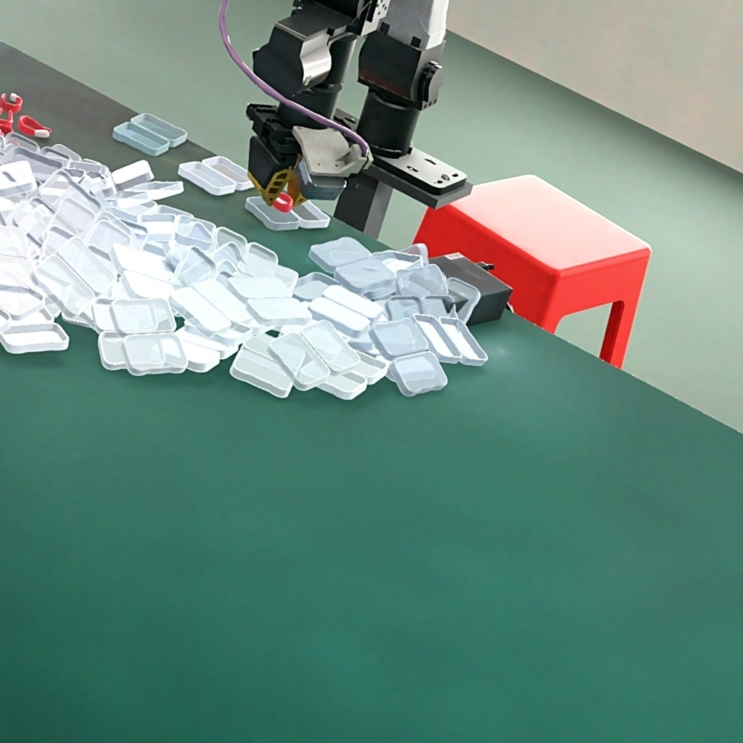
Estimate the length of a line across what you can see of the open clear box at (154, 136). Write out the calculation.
Real span ≈ 6.0 cm
Edges: (124, 122), (174, 146)
Span in pixels = √((174 - 124)² + (146 - 122)²) = 55 px
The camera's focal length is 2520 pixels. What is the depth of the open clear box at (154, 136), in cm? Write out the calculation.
Depth = focal length · real span / span in pixels = 2520 · 6.0 / 55 = 274.9 cm
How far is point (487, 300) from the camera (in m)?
2.528
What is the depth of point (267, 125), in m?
2.542
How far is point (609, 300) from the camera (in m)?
3.584
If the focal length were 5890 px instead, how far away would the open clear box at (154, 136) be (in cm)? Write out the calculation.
Depth = focal length · real span / span in pixels = 5890 · 6.0 / 55 = 642.5 cm
